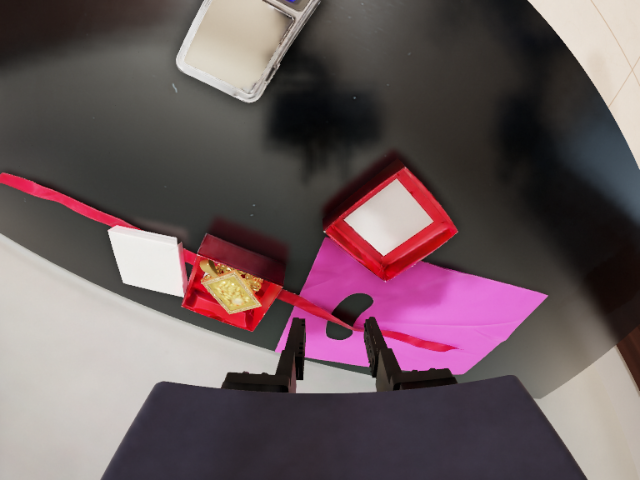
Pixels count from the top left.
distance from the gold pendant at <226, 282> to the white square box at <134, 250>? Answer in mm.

94 millimetres.

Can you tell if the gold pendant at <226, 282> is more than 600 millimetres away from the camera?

No.

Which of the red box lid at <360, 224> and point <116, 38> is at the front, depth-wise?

Point <116, 38>.

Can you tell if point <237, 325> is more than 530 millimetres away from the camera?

No.

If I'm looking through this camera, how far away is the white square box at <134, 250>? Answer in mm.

254 millimetres.

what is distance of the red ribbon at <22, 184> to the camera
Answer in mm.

212 millimetres.

